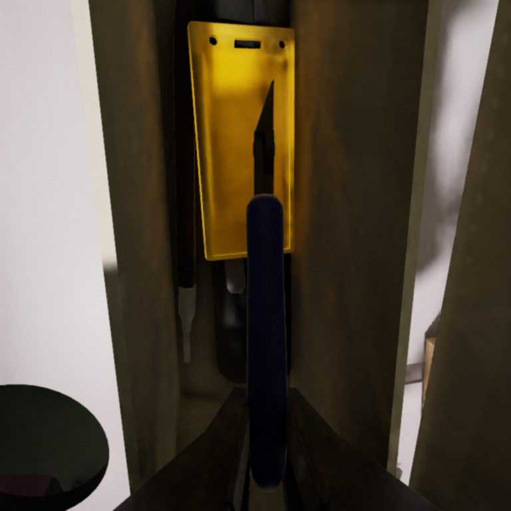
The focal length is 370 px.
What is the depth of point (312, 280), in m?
0.136
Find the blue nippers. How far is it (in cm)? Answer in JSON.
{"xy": [259, 311], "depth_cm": 9.9}
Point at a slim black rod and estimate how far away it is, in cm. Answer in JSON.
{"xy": [185, 168], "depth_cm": 14.5}
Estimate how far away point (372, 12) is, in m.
0.077
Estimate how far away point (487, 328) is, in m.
0.063
